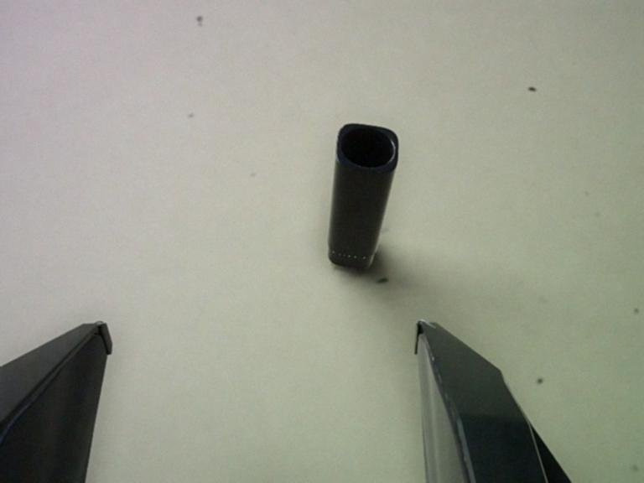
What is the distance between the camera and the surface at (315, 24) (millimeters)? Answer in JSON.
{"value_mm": 177}

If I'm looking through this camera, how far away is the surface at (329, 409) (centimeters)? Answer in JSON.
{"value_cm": 11.8}

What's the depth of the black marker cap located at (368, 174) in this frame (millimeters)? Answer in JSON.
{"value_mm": 107}

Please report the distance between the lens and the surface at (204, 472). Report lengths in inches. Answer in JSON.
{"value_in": 4.4}

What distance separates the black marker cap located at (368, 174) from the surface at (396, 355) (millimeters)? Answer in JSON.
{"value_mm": 38}

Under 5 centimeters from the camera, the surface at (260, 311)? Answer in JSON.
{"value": false}

